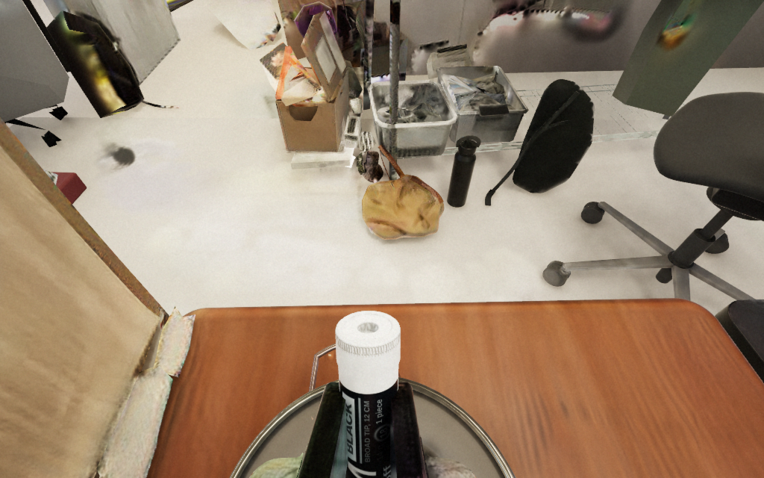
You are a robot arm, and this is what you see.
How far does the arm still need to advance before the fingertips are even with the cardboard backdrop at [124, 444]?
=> 2.0 inches forward.
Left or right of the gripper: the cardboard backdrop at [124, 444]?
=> For the cardboard backdrop at [124, 444], it's left.
